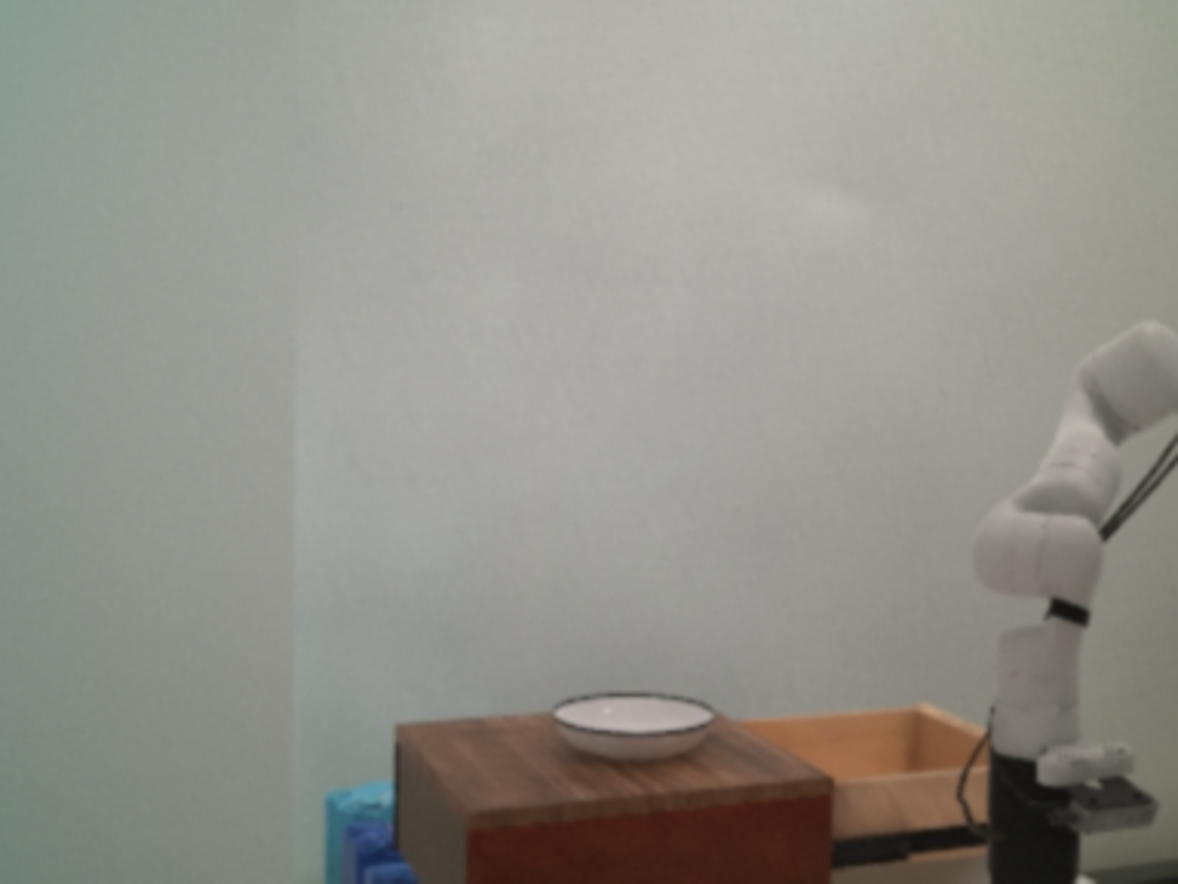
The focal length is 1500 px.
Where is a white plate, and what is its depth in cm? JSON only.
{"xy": [654, 716], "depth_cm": 169.8}
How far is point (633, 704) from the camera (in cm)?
170.7
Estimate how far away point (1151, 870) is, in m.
2.99
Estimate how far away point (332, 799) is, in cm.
203.6
